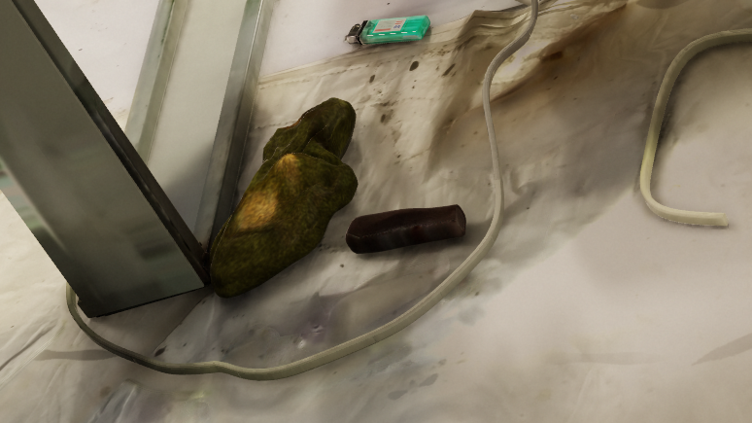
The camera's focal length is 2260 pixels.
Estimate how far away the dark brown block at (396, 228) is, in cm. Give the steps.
Actual size ~ 10.2 cm
Endpoints: (344, 238), (465, 217)
Size in the image = sqrt((465 - 344)**2 + (238 - 217)**2) = 123 px
Distance = focal length * actual size / size in the image = 2260 * 10.2 / 123 = 187.4 cm
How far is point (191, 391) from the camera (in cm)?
182.8
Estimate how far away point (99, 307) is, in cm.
194.2
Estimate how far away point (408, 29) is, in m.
2.011
